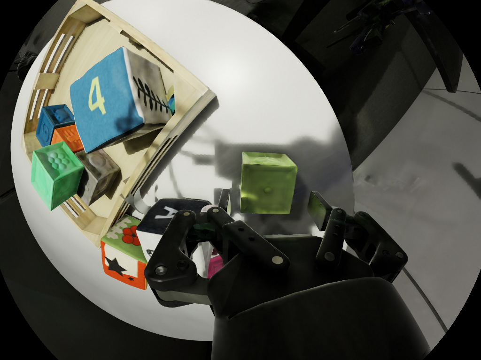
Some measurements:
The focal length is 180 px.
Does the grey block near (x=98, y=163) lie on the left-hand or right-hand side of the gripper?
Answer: left
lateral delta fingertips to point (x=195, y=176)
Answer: 8.6 cm left
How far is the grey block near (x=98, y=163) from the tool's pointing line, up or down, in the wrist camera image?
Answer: 2.9 cm up
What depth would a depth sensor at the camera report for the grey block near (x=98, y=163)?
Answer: about 18.3 cm
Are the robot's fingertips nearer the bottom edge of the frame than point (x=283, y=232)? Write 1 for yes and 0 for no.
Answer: 0
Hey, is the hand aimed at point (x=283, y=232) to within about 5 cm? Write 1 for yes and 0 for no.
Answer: 0
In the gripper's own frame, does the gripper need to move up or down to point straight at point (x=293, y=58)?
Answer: up
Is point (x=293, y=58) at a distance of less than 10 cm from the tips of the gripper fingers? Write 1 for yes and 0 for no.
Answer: 0
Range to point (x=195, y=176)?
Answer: about 22.5 cm
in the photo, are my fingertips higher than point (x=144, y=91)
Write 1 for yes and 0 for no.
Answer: 0
